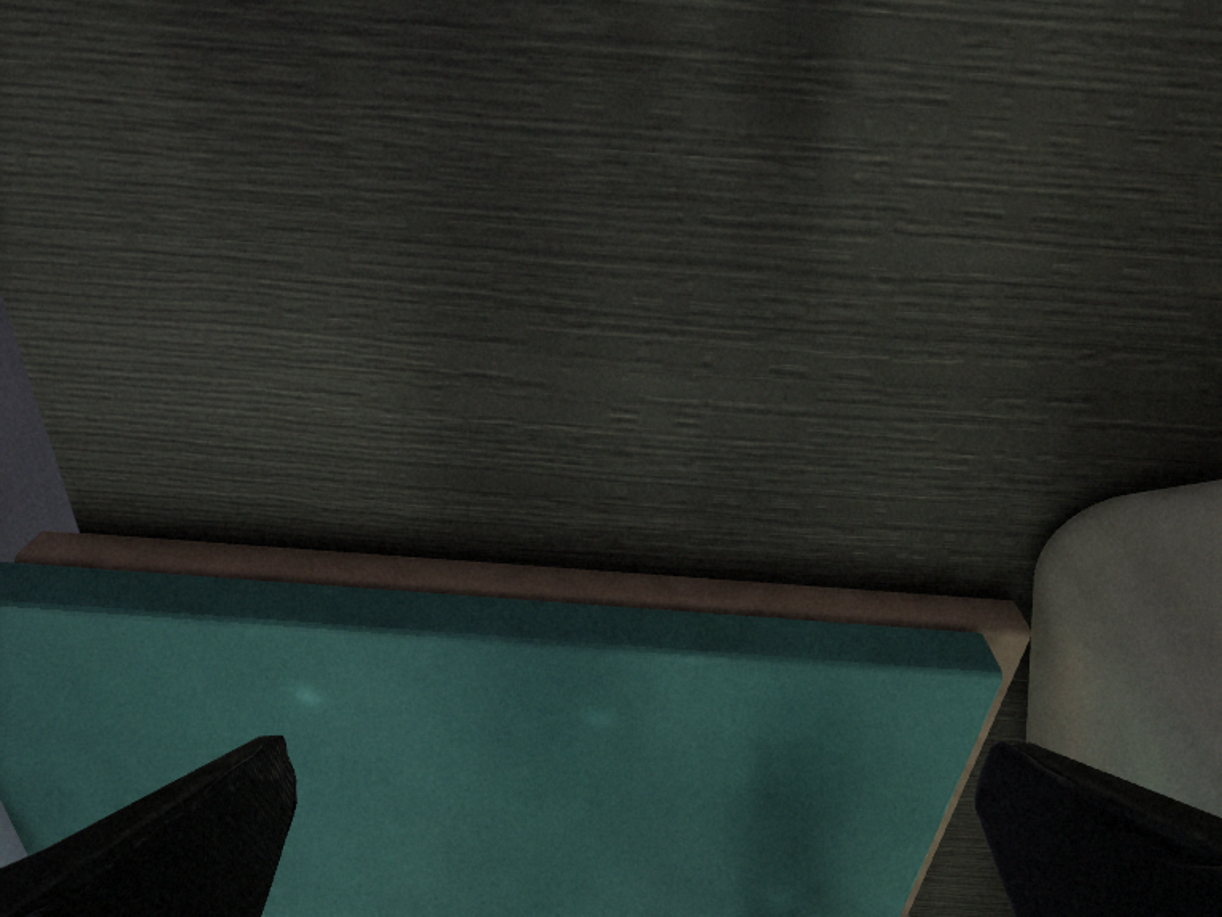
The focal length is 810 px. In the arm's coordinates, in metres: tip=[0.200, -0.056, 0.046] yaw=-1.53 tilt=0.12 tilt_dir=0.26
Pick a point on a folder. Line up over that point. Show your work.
Folder: at (123, 551)
Spot straight below the gripper: (643, 340)
Error right in the image ≈ -0.158 m
Error up in the image ≈ -0.066 m
Image right, in the arm's axes = (cos(yaw), sin(yaw)) = (cos(-1.53), sin(-1.53)) = (0.041, -0.999)
Image up, in the arm's axes = (-sin(yaw), cos(yaw)) = (0.999, 0.041)
Move = error right · image right + error up · image up = -0.158 · (0.041, -0.999) + (-0.066) · (0.999, 0.041) = (-0.072, 0.155) m
New position = tip + move = (0.200, -0.056) + (-0.072, 0.155) = (0.128, 0.099) m
Length of the move = √((-0.072)² + 0.155²) = 0.171 m
Lined up already (within 0.02 m)? 0.171 ≥ 0.02, so no
